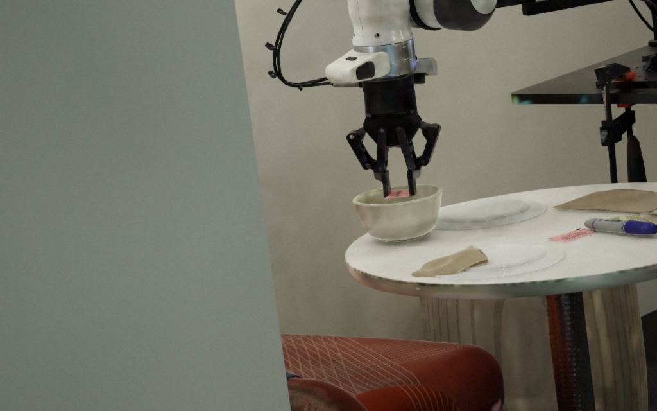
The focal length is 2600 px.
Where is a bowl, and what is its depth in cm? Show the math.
Location: (413, 221)
Endpoints: (359, 218), (439, 209)
Apparent span = sqrt((439 - 359)^2 + (218 - 209)^2) = 81 px
Real span ≈ 11.6 cm
Distance from the camera = focal length * real span / apparent span = 2600 * 11.6 / 81 = 372.3 cm
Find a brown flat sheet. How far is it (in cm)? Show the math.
Location: (437, 268)
Endpoints: (417, 277), (483, 252)
Apparent span = sqrt((483 - 417)^2 + (277 - 252)^2) = 71 px
Real span ≈ 9.5 cm
Distance from the camera = focal length * real span / apparent span = 2600 * 9.5 / 71 = 347.9 cm
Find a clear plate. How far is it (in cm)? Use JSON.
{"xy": [502, 257], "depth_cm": 352.9}
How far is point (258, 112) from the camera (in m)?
4.762
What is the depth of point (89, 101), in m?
2.354
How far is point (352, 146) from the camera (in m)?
3.767
